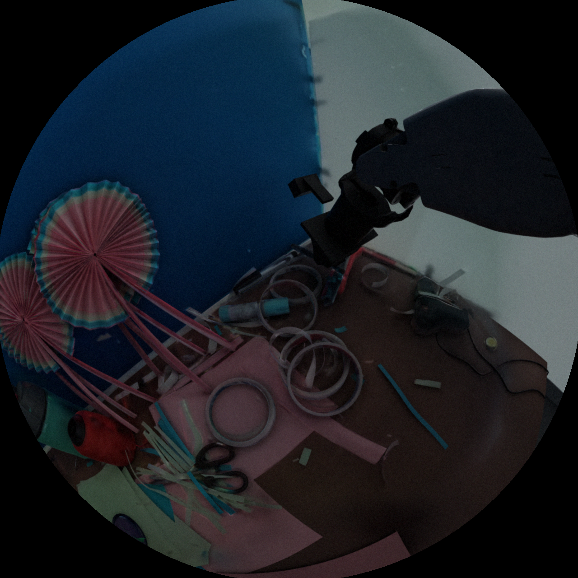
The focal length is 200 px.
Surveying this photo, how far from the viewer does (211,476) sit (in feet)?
0.480

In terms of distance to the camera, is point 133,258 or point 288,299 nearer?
point 133,258

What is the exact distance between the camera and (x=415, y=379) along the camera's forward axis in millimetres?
206

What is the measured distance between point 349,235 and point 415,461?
0.933 feet

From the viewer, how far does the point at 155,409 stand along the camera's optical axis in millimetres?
209

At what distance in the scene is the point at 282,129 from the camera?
0.253 metres

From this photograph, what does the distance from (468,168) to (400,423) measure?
0.253 meters

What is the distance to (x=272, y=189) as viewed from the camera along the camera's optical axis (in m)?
0.309

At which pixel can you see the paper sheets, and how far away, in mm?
[260,516], 115 mm

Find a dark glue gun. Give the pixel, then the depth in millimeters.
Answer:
[423,312], 248 millimeters

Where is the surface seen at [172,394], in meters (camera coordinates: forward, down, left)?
(0.227, 0.149, 0.165)

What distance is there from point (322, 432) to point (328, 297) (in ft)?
0.626

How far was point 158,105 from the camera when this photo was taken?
125 millimetres

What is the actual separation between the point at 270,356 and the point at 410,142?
27.4cm

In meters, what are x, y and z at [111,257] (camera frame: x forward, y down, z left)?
(0.144, -0.031, 0.176)

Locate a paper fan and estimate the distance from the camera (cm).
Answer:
(70, 224), 10.5 cm

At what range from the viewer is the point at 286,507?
12.5 centimetres

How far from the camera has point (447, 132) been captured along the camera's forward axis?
0.222ft

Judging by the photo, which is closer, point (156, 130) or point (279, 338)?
point (156, 130)

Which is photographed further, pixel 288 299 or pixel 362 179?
pixel 288 299
